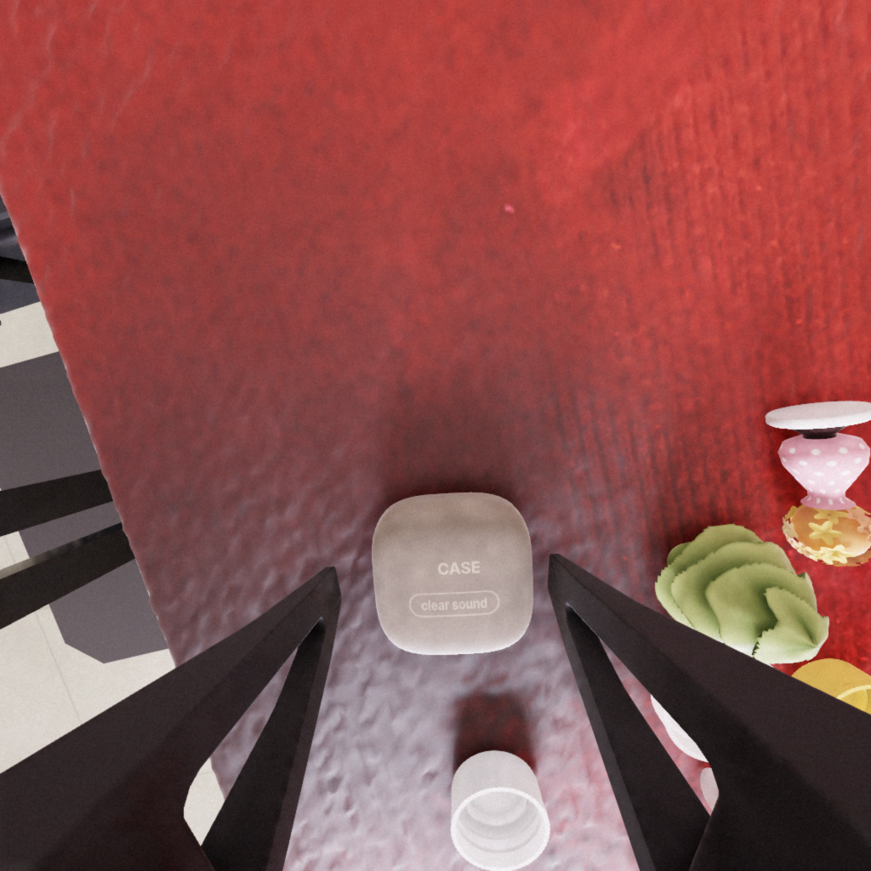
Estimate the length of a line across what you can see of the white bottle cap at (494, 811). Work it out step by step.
Actual size ≈ 3.3 cm
Opposite edges: (451, 811), (545, 811)
Size in pixels = 545 - 451 = 94 px
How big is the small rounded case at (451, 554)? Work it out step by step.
Actual size ≈ 4.8 cm
Opposite edges: (448, 493), (457, 653)
Size in pixels = √((457 - 448)² + (653 - 493)²) = 160 px
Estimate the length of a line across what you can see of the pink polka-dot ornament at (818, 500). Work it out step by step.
Actual size ≈ 4.8 cm
Opposite edges: (818, 402), (818, 558)
Size in pixels = 558 - 402 = 156 px
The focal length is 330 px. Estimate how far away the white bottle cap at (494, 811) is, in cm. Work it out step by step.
Distance = focal length · actual size / size in pixels = 330 · 3.3 / 94 = 11.6 cm
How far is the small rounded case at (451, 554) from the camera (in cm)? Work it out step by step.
Distance = focal length · actual size / size in pixels = 330 · 4.8 / 160 = 9.9 cm
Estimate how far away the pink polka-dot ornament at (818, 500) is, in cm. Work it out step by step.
Distance = focal length · actual size / size in pixels = 330 · 4.8 / 156 = 10.2 cm
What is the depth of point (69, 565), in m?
0.421
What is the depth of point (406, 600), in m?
0.096
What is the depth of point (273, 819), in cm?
6.7
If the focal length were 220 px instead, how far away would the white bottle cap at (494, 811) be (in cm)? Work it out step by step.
Distance = focal length · actual size / size in pixels = 220 · 3.3 / 94 = 7.7 cm
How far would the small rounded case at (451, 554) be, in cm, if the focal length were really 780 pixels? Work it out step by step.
Distance = focal length · actual size / size in pixels = 780 · 4.8 / 160 = 23.4 cm
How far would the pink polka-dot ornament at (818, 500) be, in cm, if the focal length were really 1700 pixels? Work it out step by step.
Distance = focal length · actual size / size in pixels = 1700 · 4.8 / 156 = 52.3 cm
